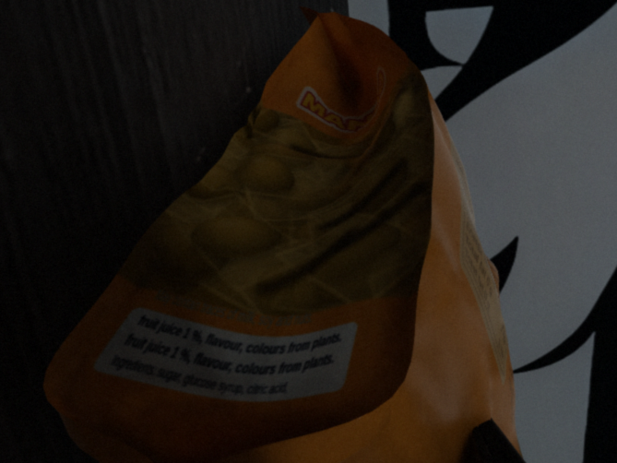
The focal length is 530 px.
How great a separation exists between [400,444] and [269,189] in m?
0.062

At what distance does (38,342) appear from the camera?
0.371ft

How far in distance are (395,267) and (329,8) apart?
7.28 inches

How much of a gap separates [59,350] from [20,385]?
1.62 inches

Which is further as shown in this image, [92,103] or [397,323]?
[92,103]

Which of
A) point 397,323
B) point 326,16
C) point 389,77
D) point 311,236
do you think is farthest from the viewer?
point 326,16

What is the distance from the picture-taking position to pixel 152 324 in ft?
0.274

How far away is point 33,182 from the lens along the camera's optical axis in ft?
0.357

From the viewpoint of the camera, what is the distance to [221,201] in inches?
4.19

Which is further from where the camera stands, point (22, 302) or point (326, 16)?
point (326, 16)

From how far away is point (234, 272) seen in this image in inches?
3.62

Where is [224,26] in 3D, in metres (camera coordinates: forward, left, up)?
(0.161, 0.025, 0.063)

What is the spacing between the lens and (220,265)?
93mm

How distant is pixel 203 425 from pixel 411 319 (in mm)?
32

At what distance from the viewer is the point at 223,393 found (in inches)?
3.04

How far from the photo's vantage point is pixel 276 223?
0.104 metres

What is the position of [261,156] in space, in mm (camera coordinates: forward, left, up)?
(121, 10, 17)
